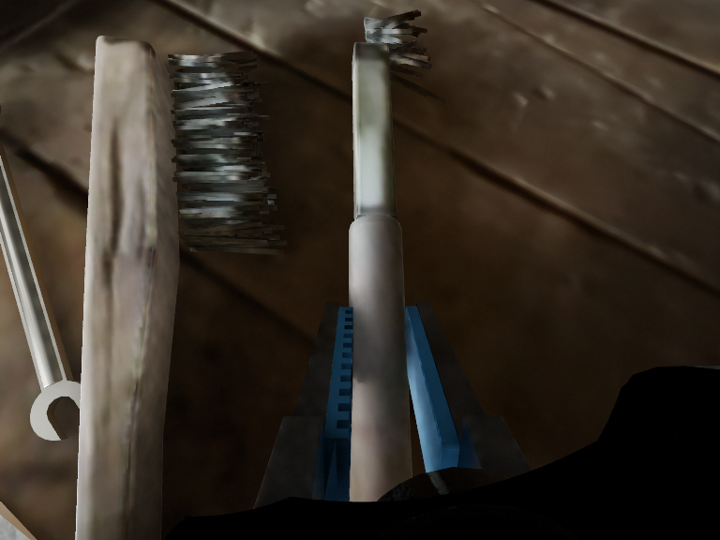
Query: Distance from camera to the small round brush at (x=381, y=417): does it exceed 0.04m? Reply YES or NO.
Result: YES
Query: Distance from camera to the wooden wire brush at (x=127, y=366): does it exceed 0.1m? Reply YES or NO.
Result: YES
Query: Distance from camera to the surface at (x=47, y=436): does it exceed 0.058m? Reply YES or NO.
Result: YES
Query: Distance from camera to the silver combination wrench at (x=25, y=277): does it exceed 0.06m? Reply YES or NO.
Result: YES
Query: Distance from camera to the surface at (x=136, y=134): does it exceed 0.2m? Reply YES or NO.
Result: NO
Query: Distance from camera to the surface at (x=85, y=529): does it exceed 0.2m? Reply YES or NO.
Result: NO
